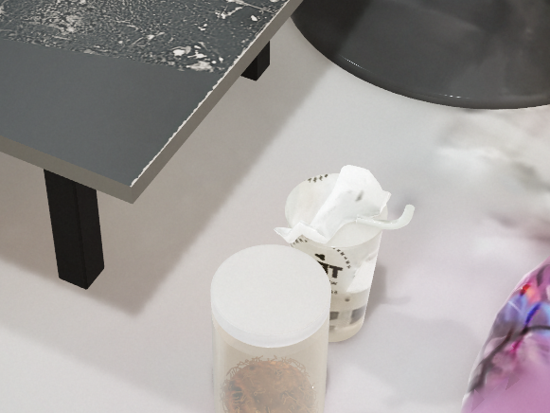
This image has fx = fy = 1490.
the spot at column 216, row 295 / the white drink cup near column 330, row 228 distance	114 millimeters
real distance the spot at column 329, row 27 to the spot at column 500, row 0	174 millimeters
the white drink cup near column 330, row 228 distance to camera	1153 millimeters
the spot at column 524, row 311 z-depth	1222 millimeters
direct distance the spot at column 338, row 242–the spot at column 254, row 307	100 millimeters
the spot at column 338, row 242 camera depth	1148 millimeters
range to the spot at column 254, row 307	1087 millimeters
